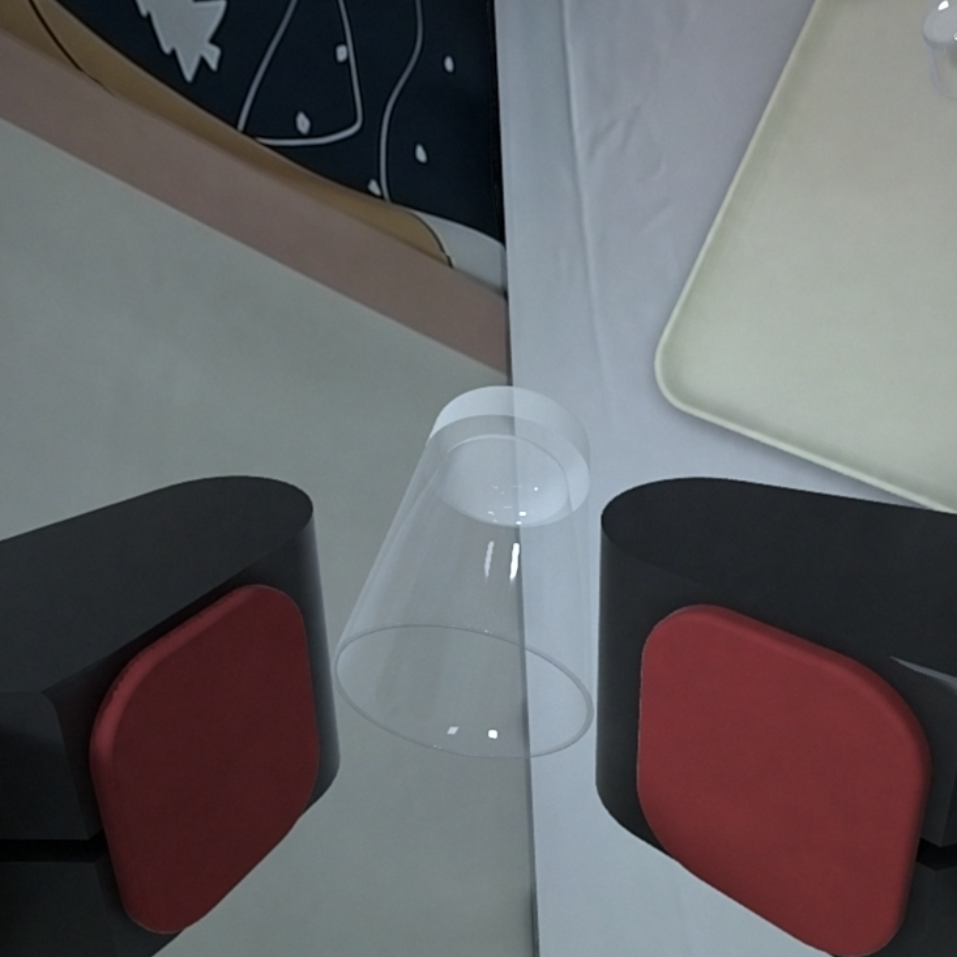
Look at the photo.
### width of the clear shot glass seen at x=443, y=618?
~2.8 centimeters

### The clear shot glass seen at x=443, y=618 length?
~5.0 centimeters

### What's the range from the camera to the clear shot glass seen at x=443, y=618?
~11.3 centimeters

